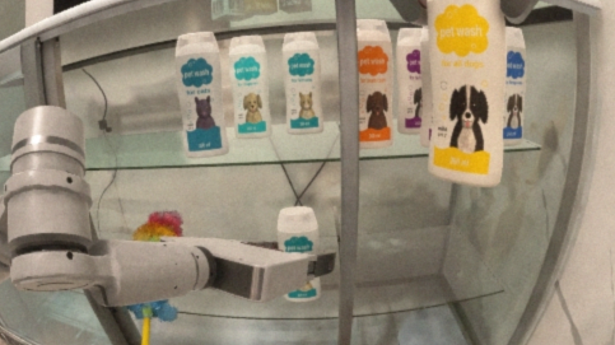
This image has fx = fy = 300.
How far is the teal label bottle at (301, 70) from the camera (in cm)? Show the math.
Actual size: about 19.9 cm
Endpoints: (300, 32), (304, 134)
Size in pixels = sqrt((304 - 300)^2 + (134 - 32)^2) = 102 px
Depth = focal length * actual size / size in pixels = 300 * 19.9 / 102 = 58.5 cm
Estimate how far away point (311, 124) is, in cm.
58.6
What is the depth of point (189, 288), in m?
0.243
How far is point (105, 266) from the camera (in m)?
0.170
